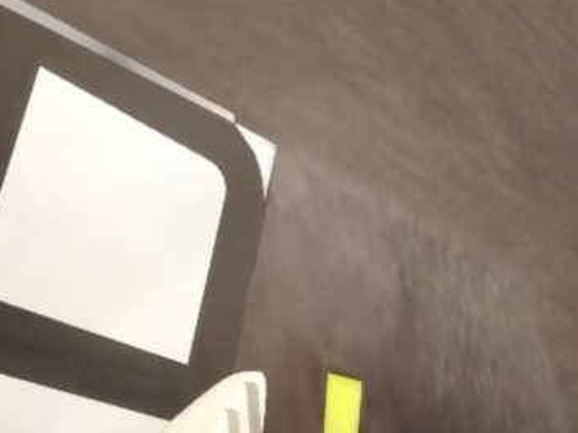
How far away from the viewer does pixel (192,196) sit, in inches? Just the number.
8.4
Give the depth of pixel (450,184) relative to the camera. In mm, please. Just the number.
281
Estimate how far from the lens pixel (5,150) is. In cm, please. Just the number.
18.4
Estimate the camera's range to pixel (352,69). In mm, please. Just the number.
261
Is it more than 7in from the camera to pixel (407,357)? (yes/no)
yes
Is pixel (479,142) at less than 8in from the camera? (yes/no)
no
